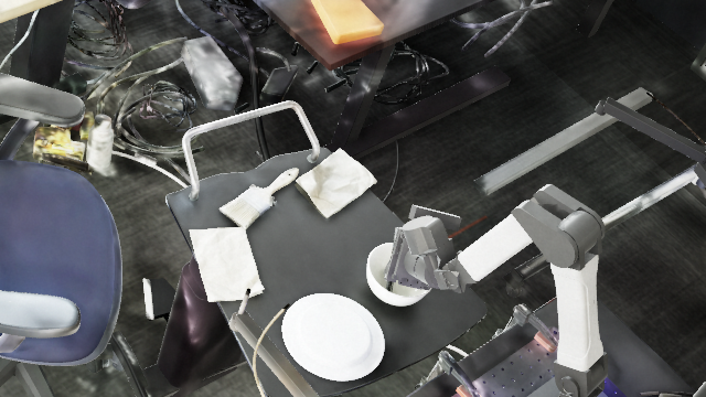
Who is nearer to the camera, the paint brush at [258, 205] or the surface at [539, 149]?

the paint brush at [258, 205]

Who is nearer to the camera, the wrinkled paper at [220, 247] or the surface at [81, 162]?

the wrinkled paper at [220, 247]

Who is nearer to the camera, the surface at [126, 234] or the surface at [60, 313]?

the surface at [60, 313]

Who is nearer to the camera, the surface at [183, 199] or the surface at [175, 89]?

the surface at [183, 199]

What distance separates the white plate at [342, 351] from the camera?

~2.35 meters

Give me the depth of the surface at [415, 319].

~2.47 meters

